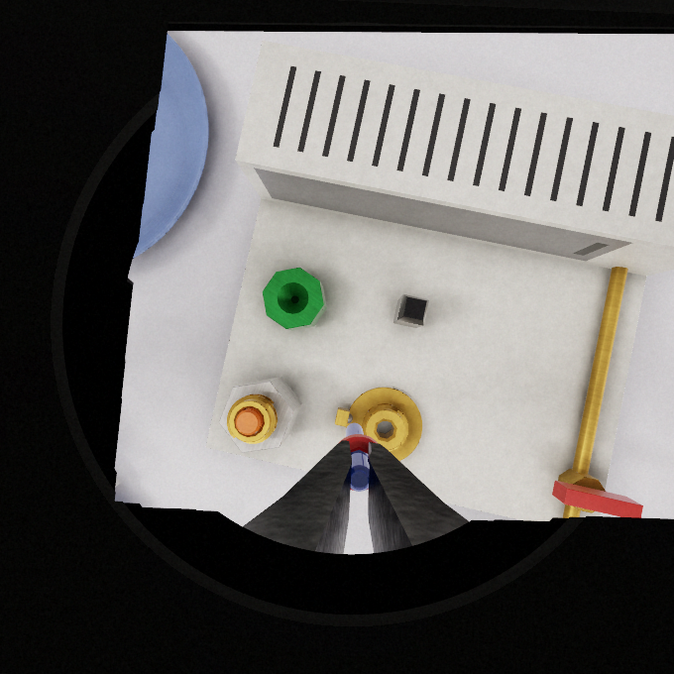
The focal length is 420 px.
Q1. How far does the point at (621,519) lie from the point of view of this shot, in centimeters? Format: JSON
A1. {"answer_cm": 1.4}

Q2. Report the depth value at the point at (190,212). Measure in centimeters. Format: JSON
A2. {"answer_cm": 30.1}

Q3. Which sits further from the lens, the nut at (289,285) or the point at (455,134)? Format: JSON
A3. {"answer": "nut at (289,285)"}

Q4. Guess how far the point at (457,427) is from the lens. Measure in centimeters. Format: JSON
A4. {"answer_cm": 24.2}

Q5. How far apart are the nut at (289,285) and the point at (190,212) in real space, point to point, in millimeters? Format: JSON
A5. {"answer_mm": 123}

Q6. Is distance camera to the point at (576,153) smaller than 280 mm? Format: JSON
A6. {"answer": true}

